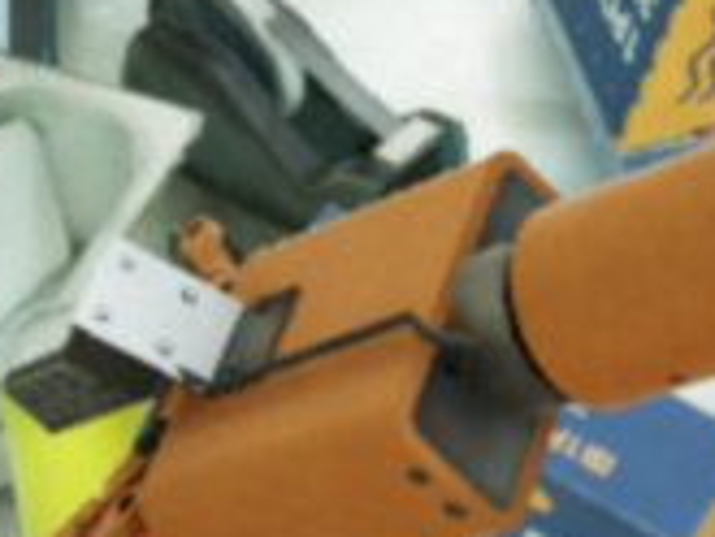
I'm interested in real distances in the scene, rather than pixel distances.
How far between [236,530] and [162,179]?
1.503ft

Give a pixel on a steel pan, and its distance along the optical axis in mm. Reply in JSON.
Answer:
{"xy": [88, 136], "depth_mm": 1024}

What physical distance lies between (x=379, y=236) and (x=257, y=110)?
50.4 cm

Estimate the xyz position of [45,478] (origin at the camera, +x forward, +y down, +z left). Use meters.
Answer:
(0.886, 0.075, 0.111)

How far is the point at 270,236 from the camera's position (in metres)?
1.081

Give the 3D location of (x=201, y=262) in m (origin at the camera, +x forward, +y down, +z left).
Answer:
(0.625, -0.002, 0.039)

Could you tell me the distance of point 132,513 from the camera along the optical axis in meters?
0.554

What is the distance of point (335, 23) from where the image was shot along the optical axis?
1.167 metres

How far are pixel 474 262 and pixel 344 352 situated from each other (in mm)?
34

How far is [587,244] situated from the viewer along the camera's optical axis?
486mm

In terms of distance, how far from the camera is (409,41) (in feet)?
3.804

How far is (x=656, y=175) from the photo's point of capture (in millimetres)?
483

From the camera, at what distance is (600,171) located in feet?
3.626

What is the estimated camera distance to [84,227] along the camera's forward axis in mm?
1064

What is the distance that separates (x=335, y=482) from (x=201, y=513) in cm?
3.9
